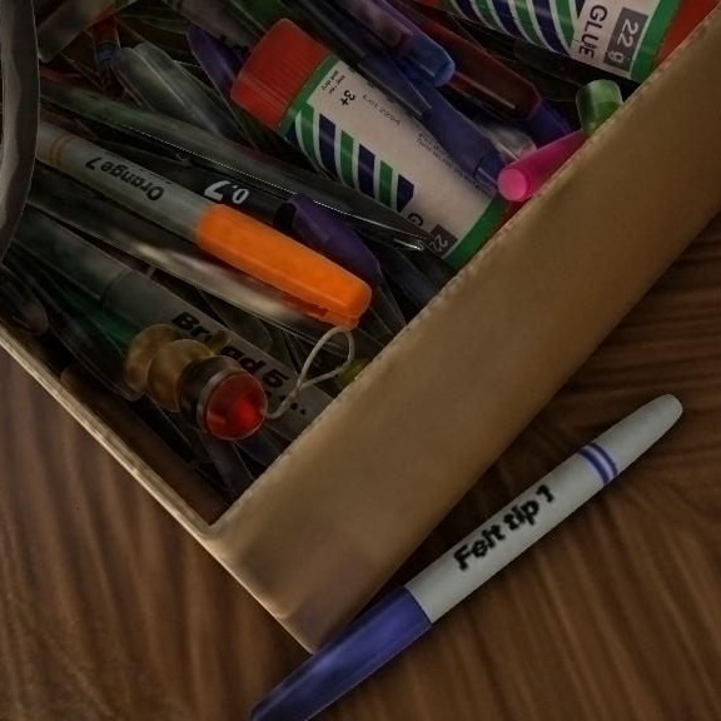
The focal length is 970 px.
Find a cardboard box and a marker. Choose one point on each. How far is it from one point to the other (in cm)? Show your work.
Cardboard box: pixel (409, 442), depth ≈ 20.0 cm
Marker: pixel (394, 632), depth ≈ 23.7 cm
Gap in the image plane ≈ 5.0 cm
Depth gap = 23.7 - 20.0 = 3.7 cm
Straight-line distance = sqrt(gap in the image plane^2 + depth gap^2) = sqrt(5.0^2 + 3.7^2) = 6.2 cm
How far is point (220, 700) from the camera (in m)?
0.246
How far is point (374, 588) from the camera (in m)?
0.248
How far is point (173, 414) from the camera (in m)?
0.256
